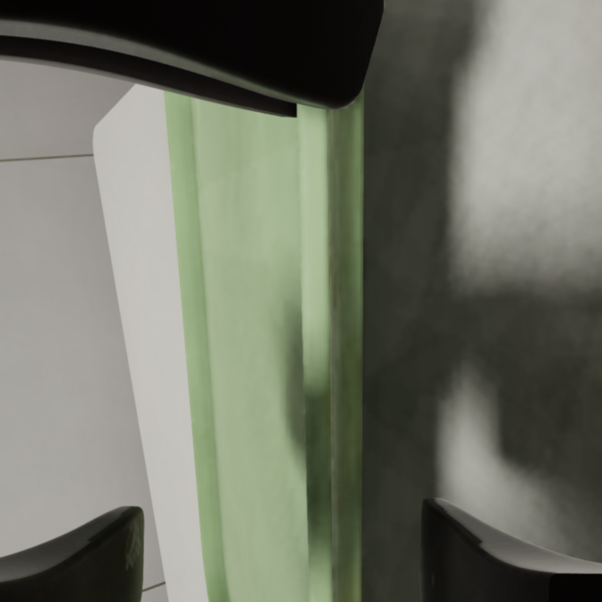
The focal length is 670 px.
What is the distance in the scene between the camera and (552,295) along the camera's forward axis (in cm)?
16.5

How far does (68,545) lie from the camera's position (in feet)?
0.373

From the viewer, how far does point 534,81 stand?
6.29 inches

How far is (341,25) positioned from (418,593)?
20.4 centimetres

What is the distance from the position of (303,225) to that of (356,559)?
0.266 ft

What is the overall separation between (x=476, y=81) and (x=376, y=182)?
54 mm

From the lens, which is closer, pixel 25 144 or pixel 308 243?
pixel 308 243

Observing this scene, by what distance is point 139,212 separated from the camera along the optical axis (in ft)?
1.568

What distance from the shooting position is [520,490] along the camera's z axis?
18.6 centimetres

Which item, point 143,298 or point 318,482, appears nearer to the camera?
point 318,482

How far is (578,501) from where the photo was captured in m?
0.168

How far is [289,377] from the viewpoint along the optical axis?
198 millimetres

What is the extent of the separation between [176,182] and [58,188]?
10.31 inches

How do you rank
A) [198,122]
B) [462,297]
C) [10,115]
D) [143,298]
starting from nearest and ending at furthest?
[462,297] → [198,122] → [143,298] → [10,115]

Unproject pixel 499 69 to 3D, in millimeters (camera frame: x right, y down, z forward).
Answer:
(50, -58, 168)

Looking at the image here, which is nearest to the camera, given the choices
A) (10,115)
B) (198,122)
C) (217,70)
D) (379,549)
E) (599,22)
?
(217,70)

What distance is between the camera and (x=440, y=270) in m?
0.201

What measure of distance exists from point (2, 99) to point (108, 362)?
9.54 inches

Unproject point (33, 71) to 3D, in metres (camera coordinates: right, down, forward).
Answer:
(-0.233, -0.201, 0.590)

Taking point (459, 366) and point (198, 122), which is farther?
point (198, 122)

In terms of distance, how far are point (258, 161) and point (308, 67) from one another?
0.351 ft

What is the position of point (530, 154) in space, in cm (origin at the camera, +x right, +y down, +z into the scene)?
(5.6, -3.6, 16.4)

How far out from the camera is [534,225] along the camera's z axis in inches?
6.55
